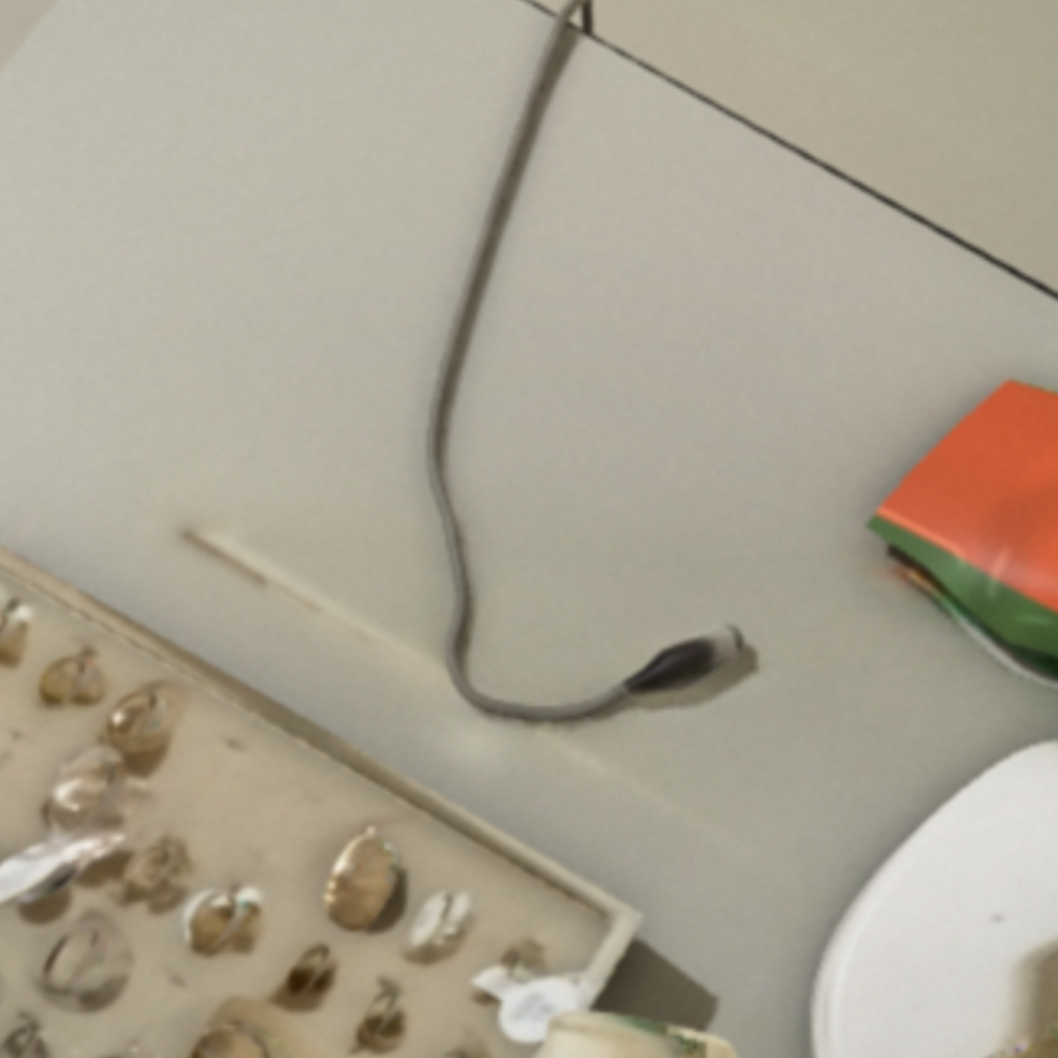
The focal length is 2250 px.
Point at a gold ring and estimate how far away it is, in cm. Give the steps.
Location: (359, 887)
Endpoints: (338, 927), (382, 839)
Size in the image = sqrt((382 - 338)^2 + (927 - 839)^2) = 98 px
Physical size: about 2.3 cm
Distance from the camera = focal length * physical size / size in the image = 2250 * 2.3 / 98 = 52.8 cm
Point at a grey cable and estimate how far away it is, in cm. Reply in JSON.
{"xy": [457, 675], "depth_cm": 57.4}
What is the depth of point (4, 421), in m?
0.602
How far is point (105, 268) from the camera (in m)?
0.617
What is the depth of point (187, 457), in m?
0.599
